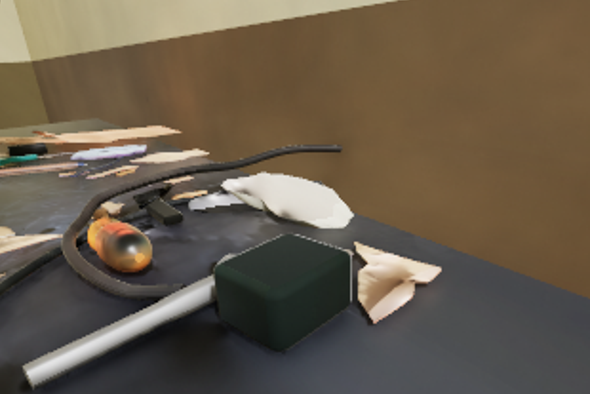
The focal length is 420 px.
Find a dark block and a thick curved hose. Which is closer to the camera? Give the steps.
Dark block: pixel (276, 276), depth ≈ 18.8 cm
Thick curved hose: pixel (162, 176), depth ≈ 37.6 cm
Comparison: 18.8 < 37.6
Closer to the camera: dark block
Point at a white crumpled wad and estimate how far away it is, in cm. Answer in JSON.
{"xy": [301, 202], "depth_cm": 33.8}
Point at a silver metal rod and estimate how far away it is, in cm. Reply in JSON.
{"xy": [39, 372], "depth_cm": 17.4}
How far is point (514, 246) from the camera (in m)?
0.338
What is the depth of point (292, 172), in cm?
56.9
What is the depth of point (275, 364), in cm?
18.5
